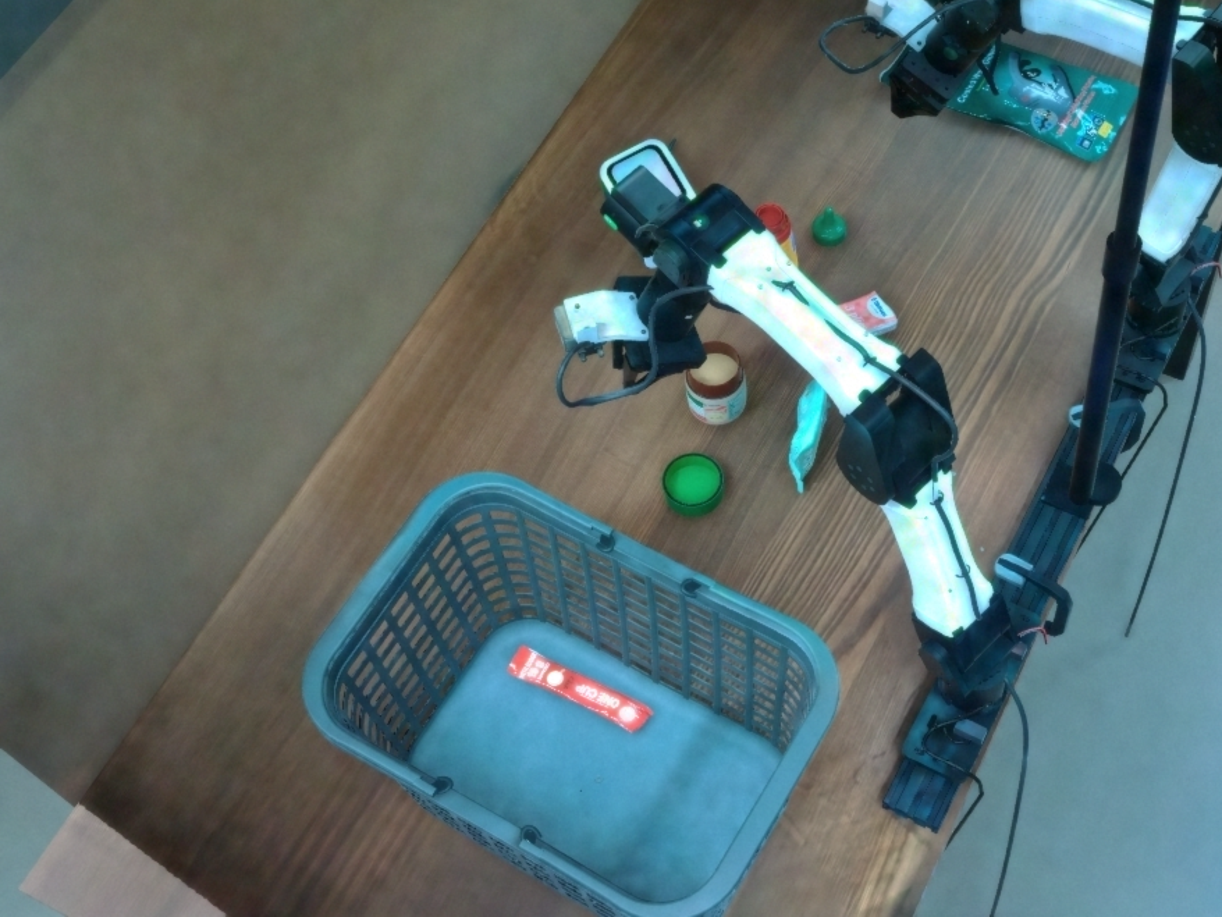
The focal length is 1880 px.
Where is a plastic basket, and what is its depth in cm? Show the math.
Location: (664, 799)
Edges: (364, 575), (780, 816)
Size in the image = √((780 − 364)² + (816 − 575)²) = 481 px
Actual size ≈ 44.2 cm
Depth = focal length × actual size / size in the image = 1880 × 44.2 / 481 = 172.8 cm
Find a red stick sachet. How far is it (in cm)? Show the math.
Location: (585, 693)
Edges: (513, 657), (644, 722)
Size in the image = √((644 − 513)² + (722 − 657)²) = 146 px
Actual size ≈ 15.4 cm
Depth = focal length × actual size / size in the image = 1880 × 15.4 / 146 = 198.3 cm
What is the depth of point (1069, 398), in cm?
210.6
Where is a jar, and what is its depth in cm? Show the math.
Location: (704, 388)
Edges: (715, 340), (715, 424)
Size in the image = 424 − 340 = 84 px
Actual size ≈ 9.5 cm
Depth = focal length × actual size / size in the image = 1880 × 9.5 / 84 = 212.6 cm
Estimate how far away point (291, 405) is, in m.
2.012
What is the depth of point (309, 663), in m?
1.685
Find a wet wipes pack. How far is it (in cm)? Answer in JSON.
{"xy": [810, 436], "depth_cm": 201.9}
